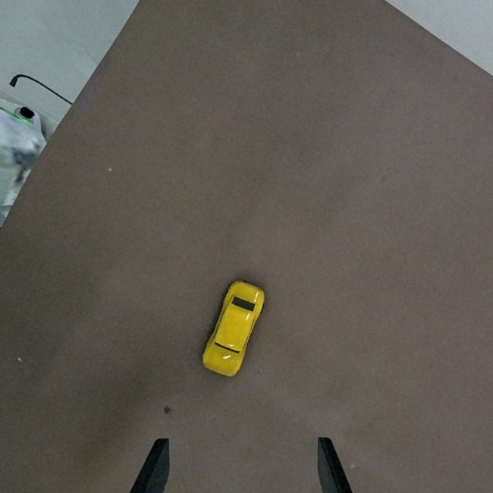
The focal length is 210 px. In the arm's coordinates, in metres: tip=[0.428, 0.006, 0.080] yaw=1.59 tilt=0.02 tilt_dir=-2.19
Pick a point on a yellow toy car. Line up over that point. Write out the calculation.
Yellow toy car: pixel (217, 354)
Where the gripper would land: (250, 337)
Offset right in the image ≈ -0.036 m
Offset up in the image ≈ -0.008 m
Image right, in the arm's axes = (cos(yaw), sin(yaw)) = (cos(1.59), sin(1.59)) = (-0.019, 1.000)
Image up, in the arm's axes = (-sin(yaw), cos(yaw)) = (-1.000, -0.019)
Move = offset right × image right + offset up × image up = -0.036 × (-0.019, 1.000) + (-0.008) × (-1.000, -0.019) = (0.009, -0.036) m
Target = tip + move = (0.428, 0.006) + (0.009, -0.036) = (0.437, -0.030) m
Length of the move = √(0.009² + (-0.036)²) = 0.037 m
Lined up to begin with (within 0.02 m)? 0.037 ≥ 0.02, so no
